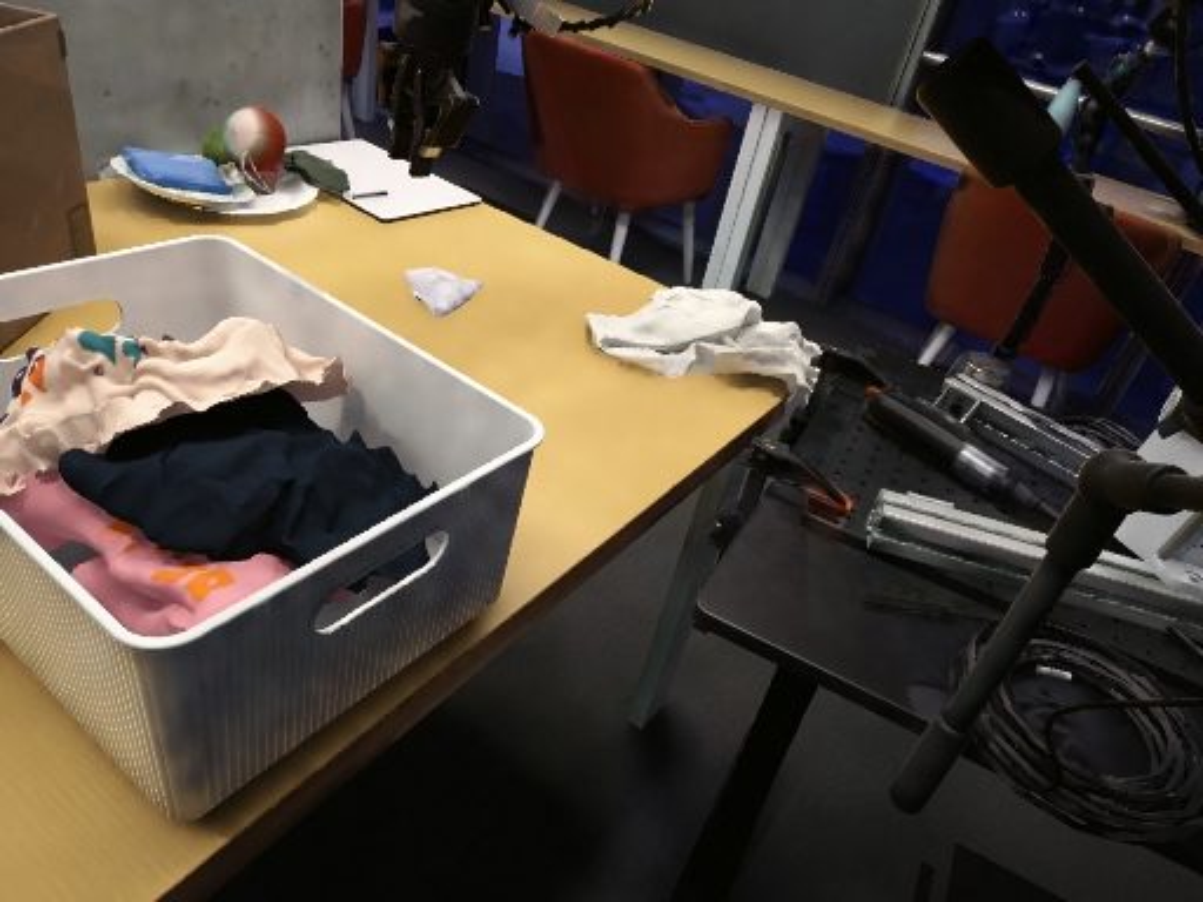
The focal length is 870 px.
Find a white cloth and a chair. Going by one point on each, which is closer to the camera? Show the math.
White cloth: pixel (663, 346), depth: about 105.1 cm
Chair: pixel (630, 118), depth: about 249.2 cm
Comparison: 105.1 < 249.2
Closer to the camera: white cloth
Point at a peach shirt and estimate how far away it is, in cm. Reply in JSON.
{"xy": [111, 377], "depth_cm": 56.5}
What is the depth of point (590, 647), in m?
1.639
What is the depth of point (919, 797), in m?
0.607
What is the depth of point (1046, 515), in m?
0.808
